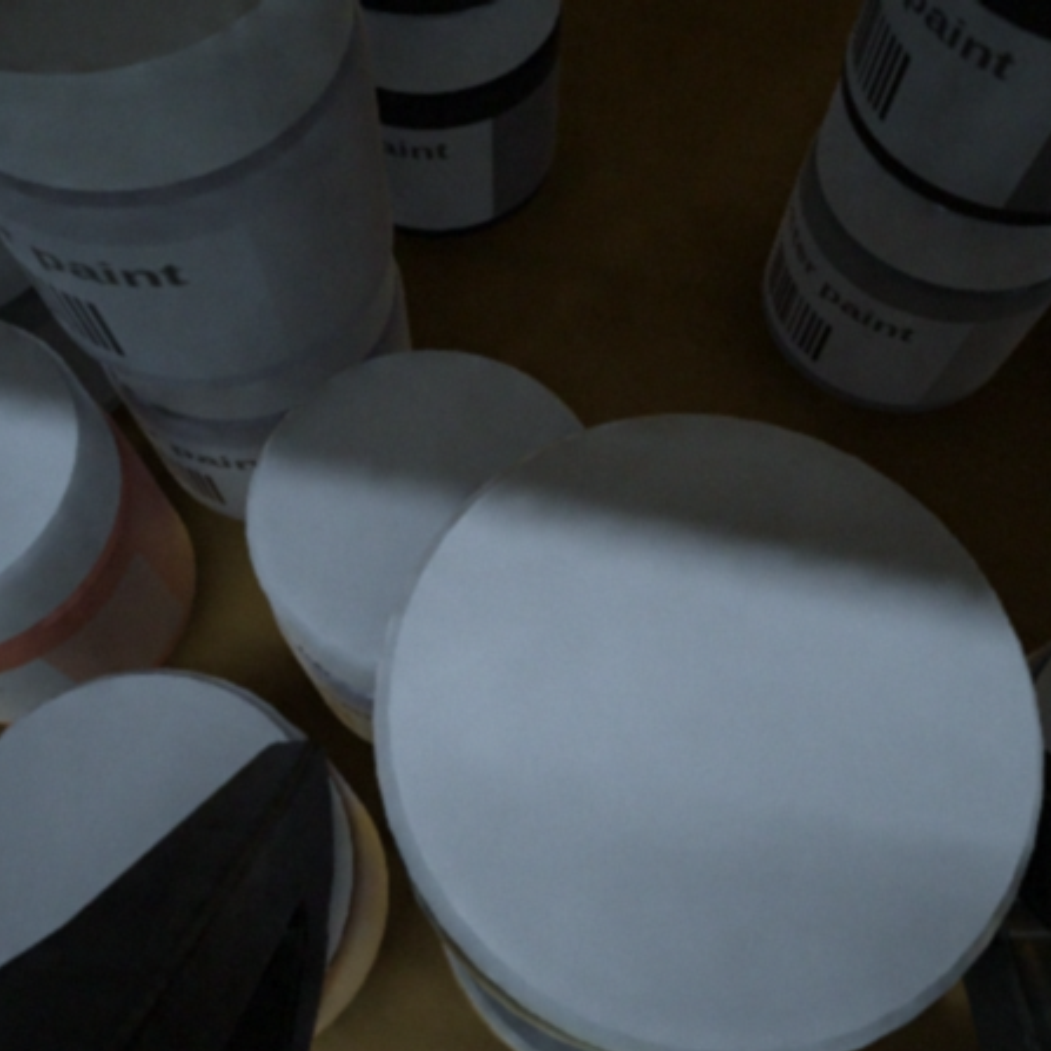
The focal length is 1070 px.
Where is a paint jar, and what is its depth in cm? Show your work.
Position in the image: (842, 335)
Edge pixels: (776, 237), (1015, 346)
Apparent size = √((1015 - 776)² + (346 - 237)²) = 263 px
Physical size ≈ 4.4 cm
Distance = focal length × physical size / apparent size = 1070 × 4.4 / 263 = 17.9 cm
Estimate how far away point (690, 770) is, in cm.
7.1
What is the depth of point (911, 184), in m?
0.150
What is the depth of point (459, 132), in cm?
18.5
